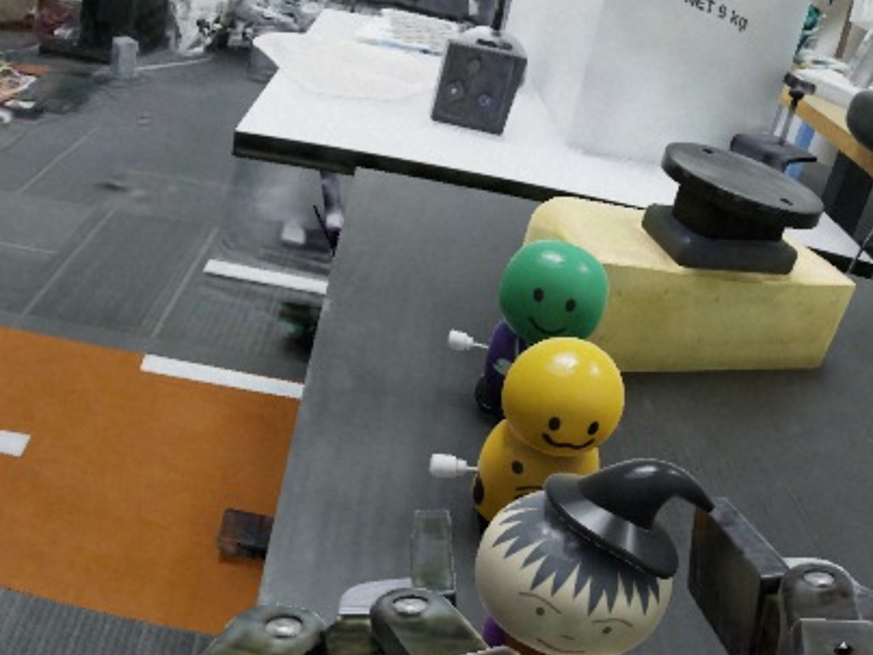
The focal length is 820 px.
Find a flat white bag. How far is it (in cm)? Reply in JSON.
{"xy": [288, 50], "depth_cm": 102.3}
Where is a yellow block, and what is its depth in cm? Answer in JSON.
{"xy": [677, 266], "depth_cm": 30.0}
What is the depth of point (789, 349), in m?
0.34
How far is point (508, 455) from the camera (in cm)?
20.7
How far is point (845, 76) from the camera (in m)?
1.14
